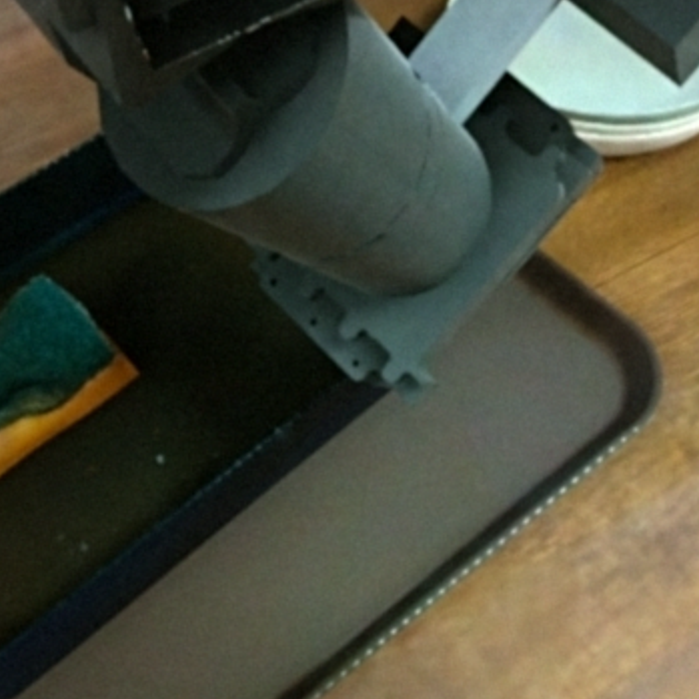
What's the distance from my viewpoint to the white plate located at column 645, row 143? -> 50.8 cm.
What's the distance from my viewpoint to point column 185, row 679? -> 34.9 cm.
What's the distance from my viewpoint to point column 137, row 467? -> 37.0 cm.
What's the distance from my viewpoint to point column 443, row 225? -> 23.9 cm.
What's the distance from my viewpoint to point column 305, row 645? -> 35.4 cm.
